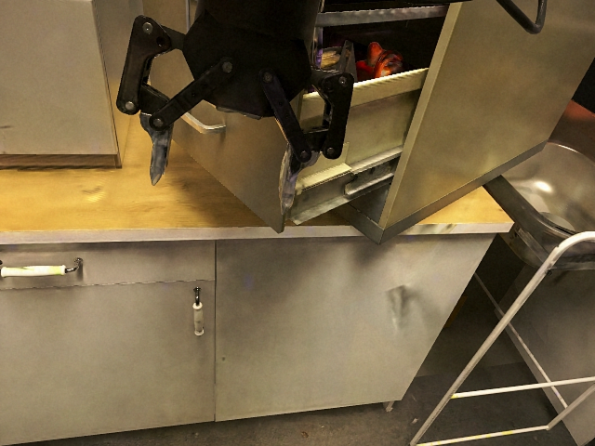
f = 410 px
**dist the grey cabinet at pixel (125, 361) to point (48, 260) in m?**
0.352 metres

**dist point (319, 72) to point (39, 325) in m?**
0.833 metres

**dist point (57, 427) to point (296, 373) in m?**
0.652 metres

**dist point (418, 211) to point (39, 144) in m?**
0.701 metres

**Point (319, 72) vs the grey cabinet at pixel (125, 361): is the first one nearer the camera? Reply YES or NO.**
YES

